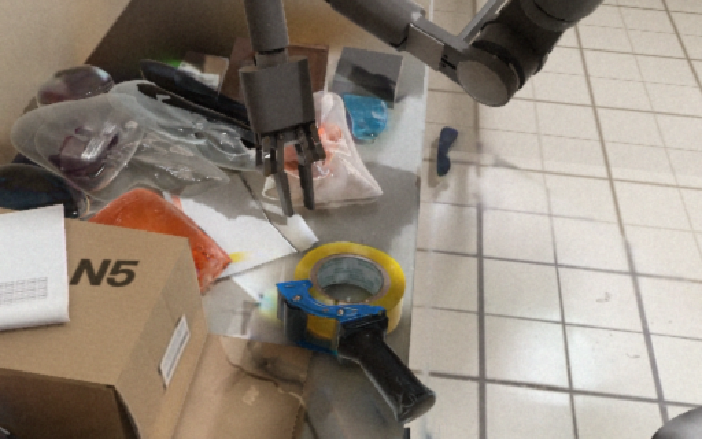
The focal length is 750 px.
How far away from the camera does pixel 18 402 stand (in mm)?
692

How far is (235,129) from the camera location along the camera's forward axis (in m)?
1.114

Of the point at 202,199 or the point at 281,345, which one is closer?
the point at 281,345

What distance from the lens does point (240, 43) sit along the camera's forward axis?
126.2 centimetres

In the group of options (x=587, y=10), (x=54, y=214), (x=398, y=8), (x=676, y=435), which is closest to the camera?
(x=676, y=435)

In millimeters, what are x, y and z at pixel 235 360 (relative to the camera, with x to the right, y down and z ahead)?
(-133, 162, 868)

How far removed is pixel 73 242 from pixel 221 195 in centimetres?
31.5

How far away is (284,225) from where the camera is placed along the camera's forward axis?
1.036m

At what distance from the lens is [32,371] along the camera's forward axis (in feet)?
2.150

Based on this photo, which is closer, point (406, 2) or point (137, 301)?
point (137, 301)

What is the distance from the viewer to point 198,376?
848 millimetres

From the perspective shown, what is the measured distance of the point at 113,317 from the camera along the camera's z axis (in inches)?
27.92

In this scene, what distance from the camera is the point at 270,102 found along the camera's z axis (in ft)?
3.121

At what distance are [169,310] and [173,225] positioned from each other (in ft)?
0.709

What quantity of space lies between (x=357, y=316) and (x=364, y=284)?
0.391 ft

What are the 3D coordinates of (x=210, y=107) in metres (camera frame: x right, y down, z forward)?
(-0.212, -0.168, 1.136)

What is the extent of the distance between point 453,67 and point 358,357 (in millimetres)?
349
